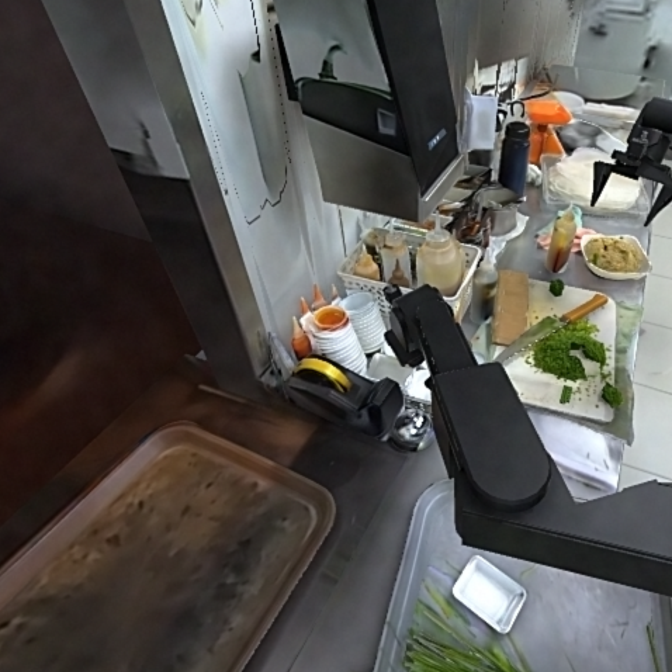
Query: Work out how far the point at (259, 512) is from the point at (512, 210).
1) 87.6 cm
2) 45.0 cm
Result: 1
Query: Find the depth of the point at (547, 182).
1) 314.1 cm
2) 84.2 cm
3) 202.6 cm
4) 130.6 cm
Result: 4
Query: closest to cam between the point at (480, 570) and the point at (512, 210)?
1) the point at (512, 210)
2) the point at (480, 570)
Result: 2
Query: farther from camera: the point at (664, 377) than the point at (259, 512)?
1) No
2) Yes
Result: 2
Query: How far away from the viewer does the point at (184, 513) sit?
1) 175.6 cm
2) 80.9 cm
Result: 2
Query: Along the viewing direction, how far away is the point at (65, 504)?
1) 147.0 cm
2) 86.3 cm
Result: 2
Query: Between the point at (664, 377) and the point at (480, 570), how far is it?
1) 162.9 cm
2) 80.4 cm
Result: 1
